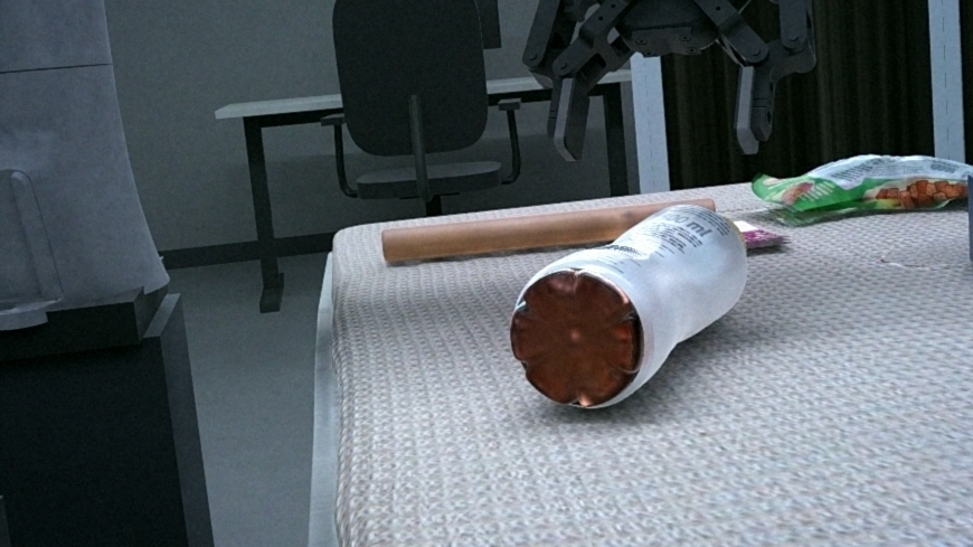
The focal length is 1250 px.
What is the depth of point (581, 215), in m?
0.897
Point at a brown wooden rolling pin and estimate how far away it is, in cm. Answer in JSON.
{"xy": [601, 229], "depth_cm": 89.5}
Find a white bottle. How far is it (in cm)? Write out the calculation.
Position in the image: (582, 345)
Edges: (602, 247), (660, 364)
Span in the image = √((660 - 602)² + (364 - 247)²) = 131 px
Physical span ≈ 5.3 cm
Distance from the camera = focal length · physical span / span in the image = 1250 · 5.3 / 131 = 50.6 cm
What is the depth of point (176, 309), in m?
0.826
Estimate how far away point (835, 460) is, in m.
0.423
